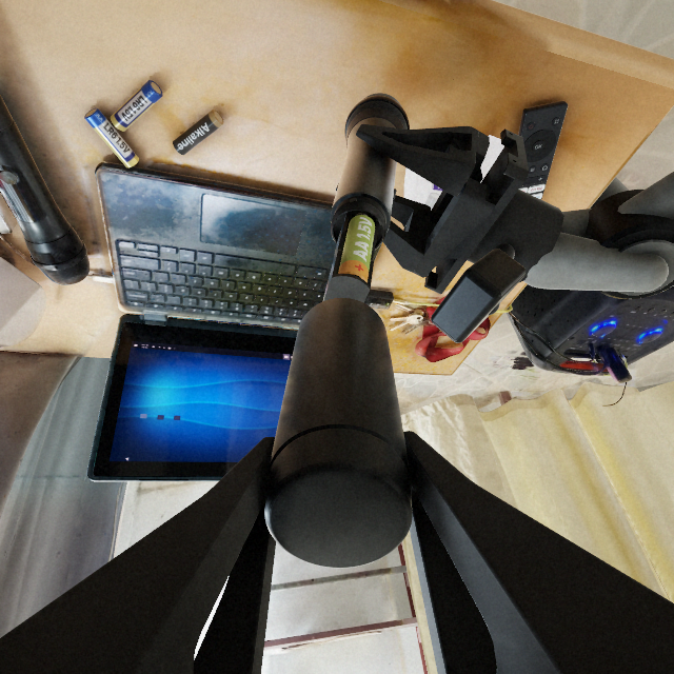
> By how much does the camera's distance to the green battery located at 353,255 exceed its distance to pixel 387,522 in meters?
0.113 meters
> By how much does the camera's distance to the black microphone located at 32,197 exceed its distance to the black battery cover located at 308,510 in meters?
0.292 meters
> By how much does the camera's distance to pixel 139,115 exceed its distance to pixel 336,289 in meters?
0.160 meters
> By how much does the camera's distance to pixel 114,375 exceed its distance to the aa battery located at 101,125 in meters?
0.147 meters
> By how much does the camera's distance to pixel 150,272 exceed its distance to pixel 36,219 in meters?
0.097 meters
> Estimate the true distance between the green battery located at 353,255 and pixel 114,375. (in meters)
0.420 meters
